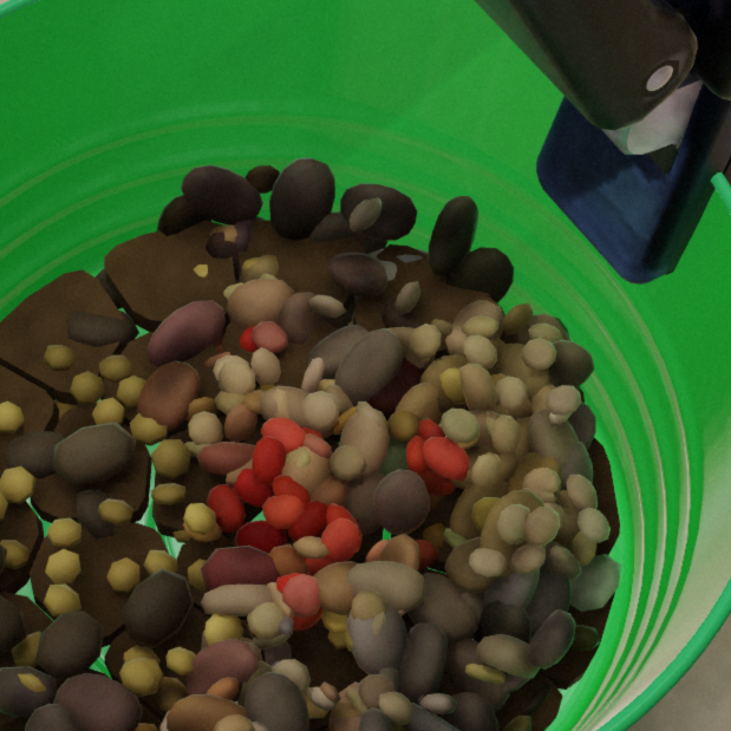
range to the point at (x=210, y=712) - 306 mm.
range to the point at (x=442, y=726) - 309 mm.
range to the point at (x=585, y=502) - 330 mm.
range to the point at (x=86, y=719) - 307 mm.
